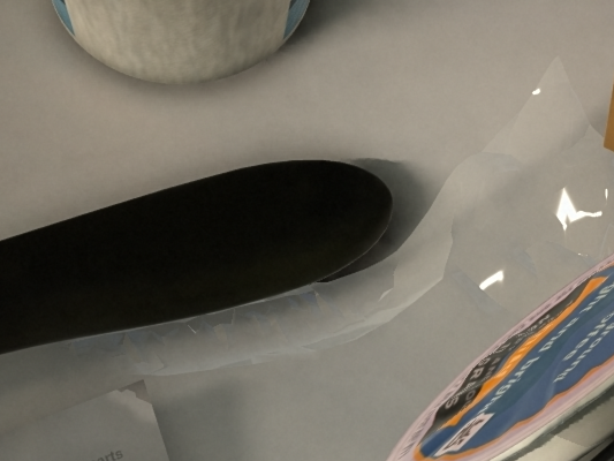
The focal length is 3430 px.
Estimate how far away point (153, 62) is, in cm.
71.3
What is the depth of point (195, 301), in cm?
67.5
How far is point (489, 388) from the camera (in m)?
0.367
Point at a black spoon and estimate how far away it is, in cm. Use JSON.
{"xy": [179, 273], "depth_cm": 67.2}
